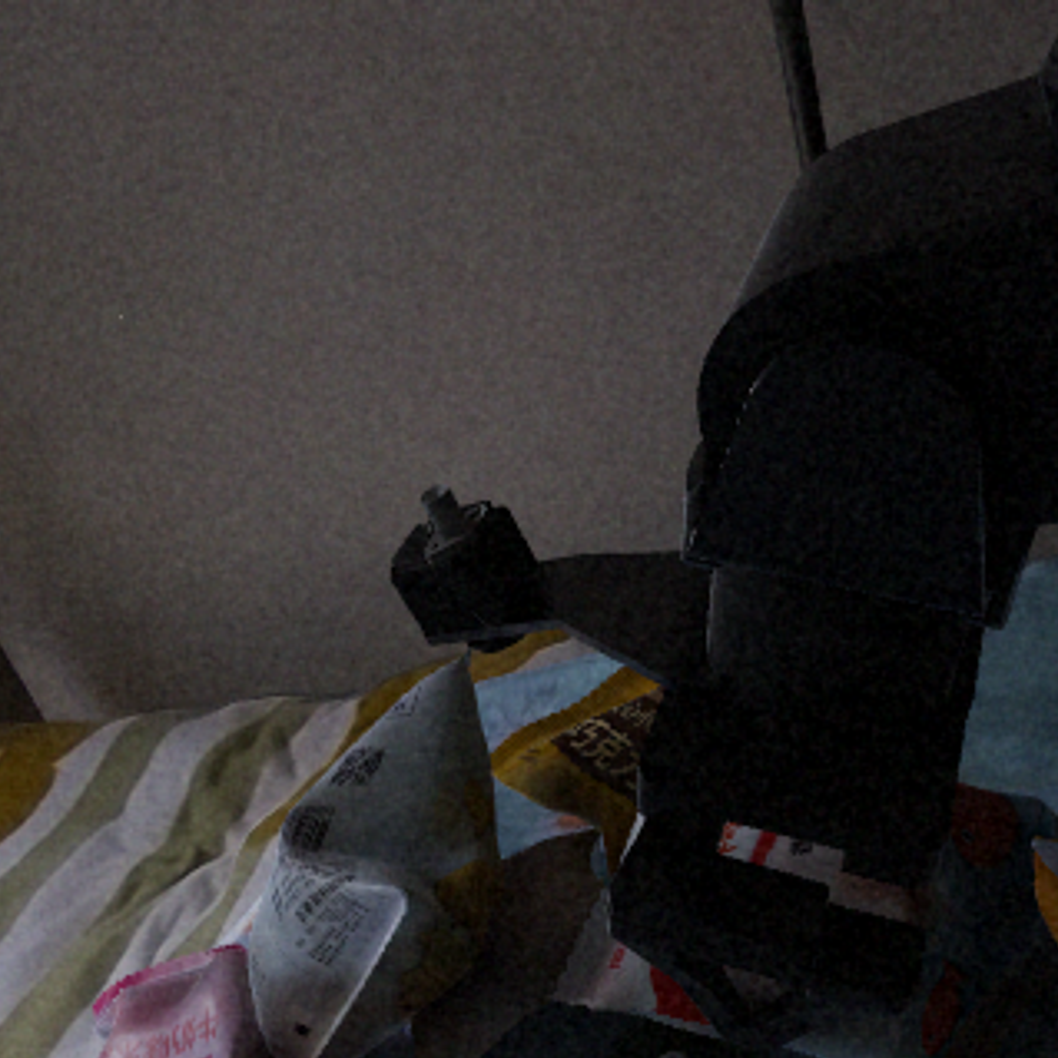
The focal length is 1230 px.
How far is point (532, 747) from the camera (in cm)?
46.1
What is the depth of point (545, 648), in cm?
87.2
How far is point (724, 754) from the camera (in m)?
0.262
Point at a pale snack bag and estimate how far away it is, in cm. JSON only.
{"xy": [363, 936], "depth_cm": 34.6}
